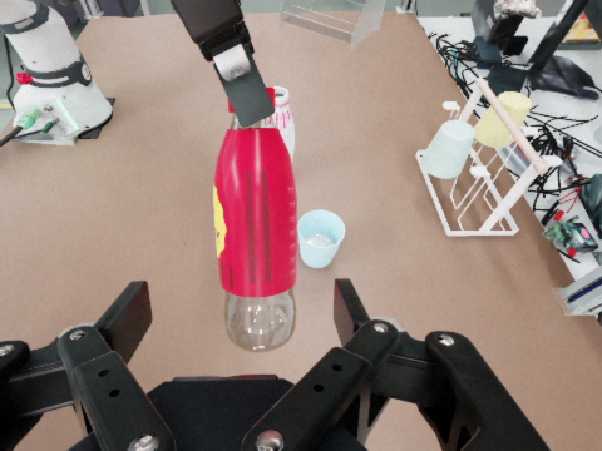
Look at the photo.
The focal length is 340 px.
Query: Determine the distance from the spot at 222,191 to the light green cup at pixel 453,159. Tell me briefly.
Result: roughly 52.8 centimetres
Query: Give me the depth of the light blue cup at pixel 319,232. Answer in a sentence.
Result: It's roughly 60.8 centimetres from the lens.
Query: Need depth of the white cup rack at pixel 538,169 from the camera. Tell me briefly.
Result: About 52.0 centimetres from the camera.
Query: Work out whether the light green cup at pixel 453,159 or the spot at 358,140 is the more distant one. Answer in a sentence.
Result: The spot at 358,140 sits farther back.
Query: What's the distance from my viewpoint to the clear acrylic stand at pixel 291,9? Tell me briefly.
Result: Depth: 116.2 centimetres.
Query: Check if the spot at 321,133 is closer to camera than the spot at 128,244.
Result: no
Query: The spot at 572,199 vs the spot at 178,335, which is nearer the lens? Tell me briefly.
Result: Going with the spot at 178,335.
